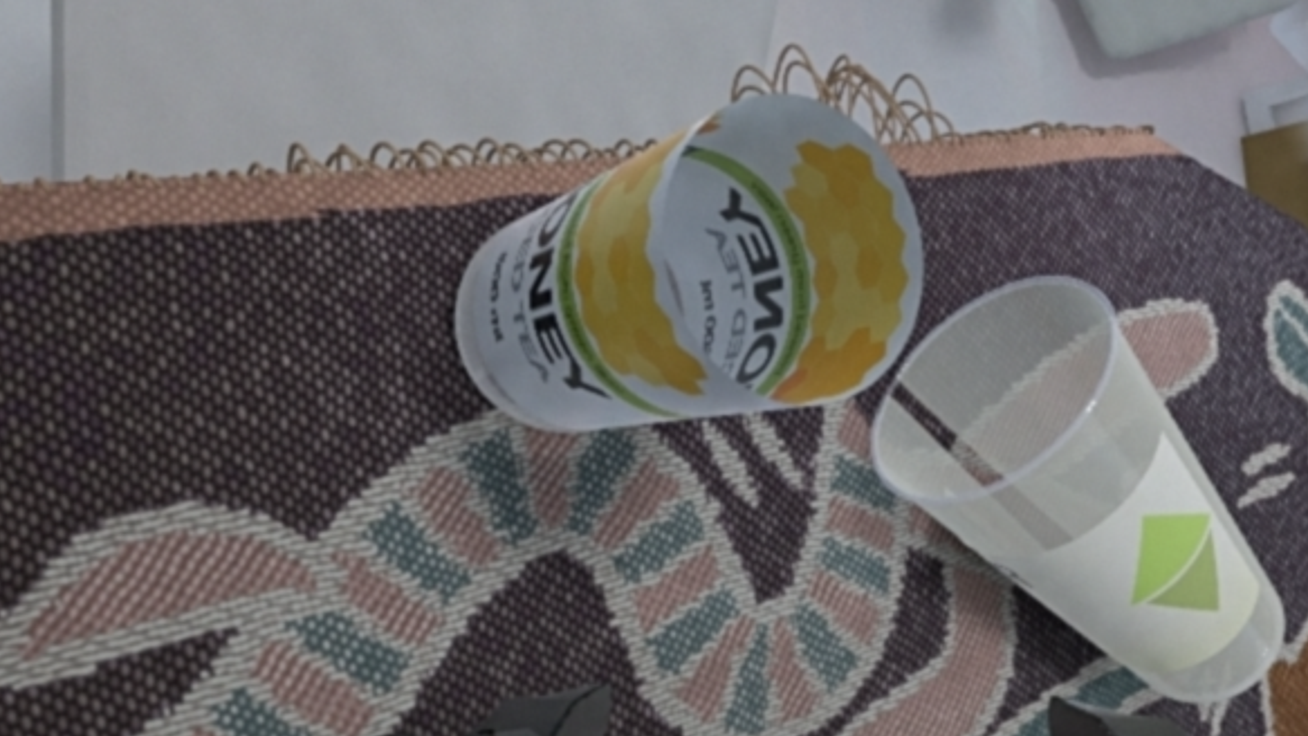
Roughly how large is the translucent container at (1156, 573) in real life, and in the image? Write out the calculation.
Real size ≈ 15.3 cm
Edge pixels: (951, 314), (1171, 697)
Apparent size = √((1171 - 951)² + (697 - 314)²) = 442 px
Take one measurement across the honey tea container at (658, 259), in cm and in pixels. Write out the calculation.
Real size ≈ 5.7 cm
Edge pixels: (623, 162), (758, 410)
Apparent size = √((758 - 623)² + (410 - 162)²) = 282 px
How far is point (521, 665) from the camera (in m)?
0.302
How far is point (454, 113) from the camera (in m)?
0.594
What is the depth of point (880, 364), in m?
0.226
